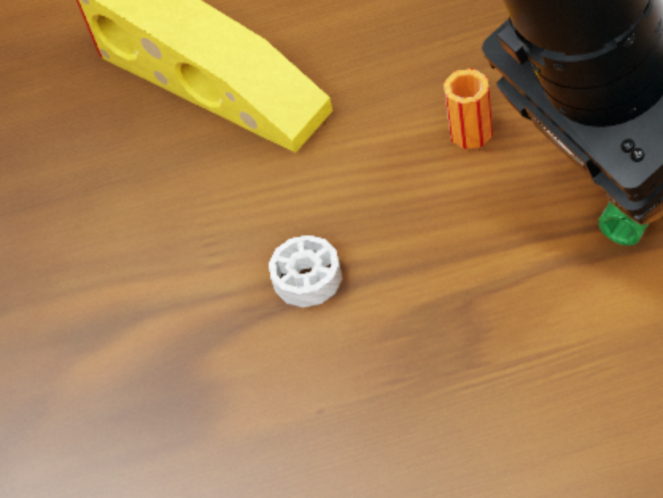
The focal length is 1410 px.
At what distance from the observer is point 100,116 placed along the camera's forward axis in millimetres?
750

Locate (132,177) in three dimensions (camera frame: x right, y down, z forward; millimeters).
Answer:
(-99, -35, 723)

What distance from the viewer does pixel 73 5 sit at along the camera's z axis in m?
0.801

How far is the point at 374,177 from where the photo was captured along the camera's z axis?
2.295 ft

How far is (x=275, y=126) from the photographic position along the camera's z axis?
0.707 metres

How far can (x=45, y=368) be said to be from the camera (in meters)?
0.663

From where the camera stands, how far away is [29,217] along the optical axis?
71.7 cm

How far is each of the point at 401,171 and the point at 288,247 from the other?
0.241 ft

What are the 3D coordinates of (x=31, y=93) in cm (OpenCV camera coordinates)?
(-15.7, -8.1, 76.7)

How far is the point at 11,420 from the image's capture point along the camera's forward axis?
64.8 cm

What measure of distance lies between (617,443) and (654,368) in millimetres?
41

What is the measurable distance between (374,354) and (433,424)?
46 millimetres

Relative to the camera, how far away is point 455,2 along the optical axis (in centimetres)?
76.1
